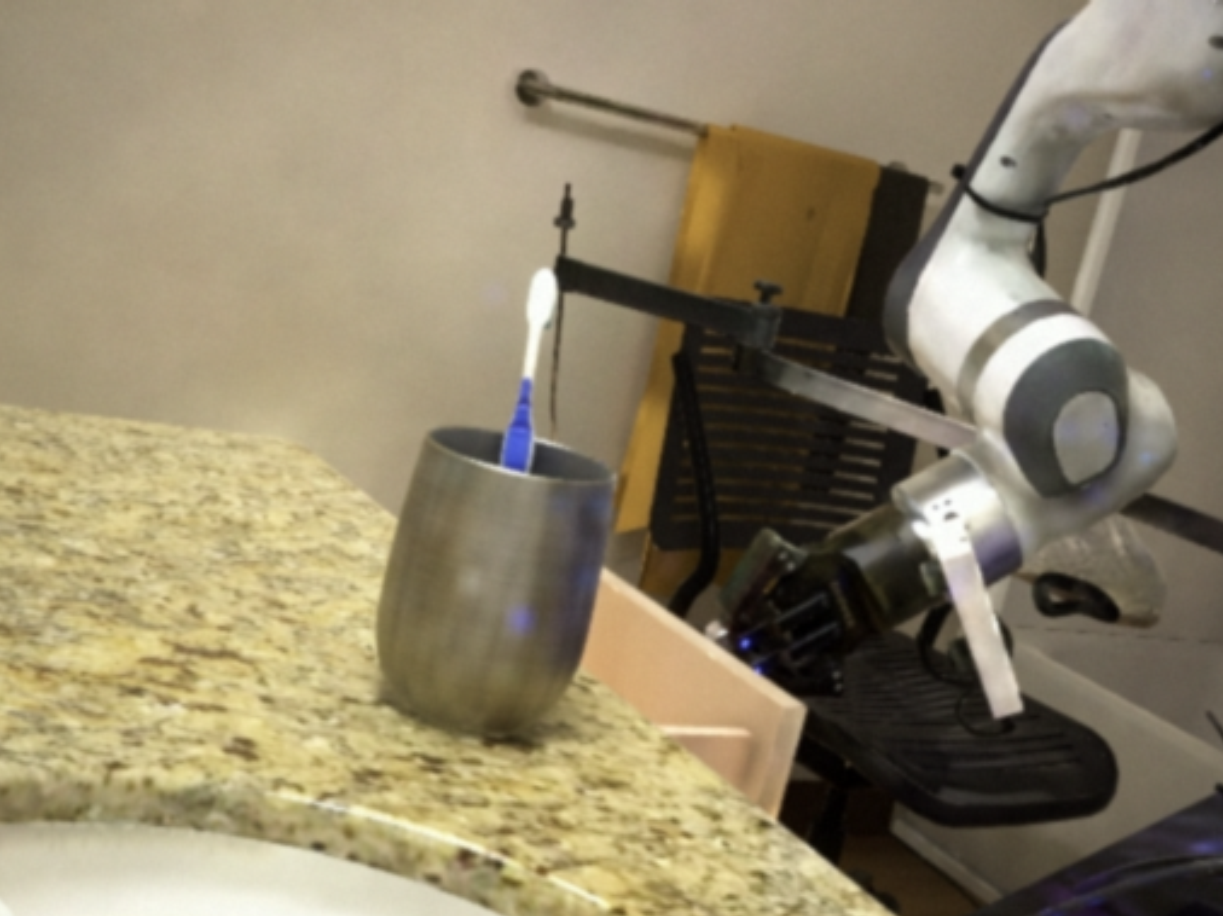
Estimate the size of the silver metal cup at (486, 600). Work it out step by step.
True span ≈ 10.7 cm
Edge pixels: (455, 726), (519, 471)
Span in pixels = √((519 - 455)² + (726 - 471)²) = 263 px
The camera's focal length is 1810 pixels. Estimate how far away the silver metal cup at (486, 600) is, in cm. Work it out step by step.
Depth = focal length × true span / span in pixels = 1810 × 10.7 / 263 = 73.6 cm
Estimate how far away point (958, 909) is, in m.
2.871
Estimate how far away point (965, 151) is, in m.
2.781
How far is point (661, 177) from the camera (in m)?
2.536
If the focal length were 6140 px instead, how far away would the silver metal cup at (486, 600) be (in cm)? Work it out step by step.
Depth = focal length × true span / span in pixels = 6140 × 10.7 / 263 = 249.8 cm
